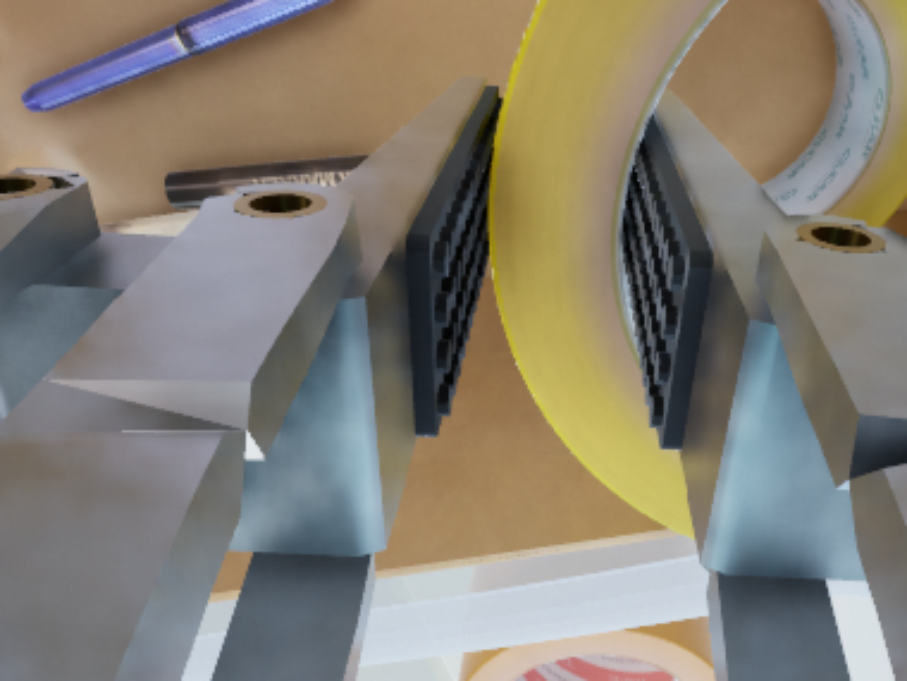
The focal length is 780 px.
left or right to line up w/ the blue pen at (x=153, y=58)? -> left
What is the depth gap between the gripper fingertips and the blue pen at (x=153, y=58), along the approach direction only, in cm? -> 17.4
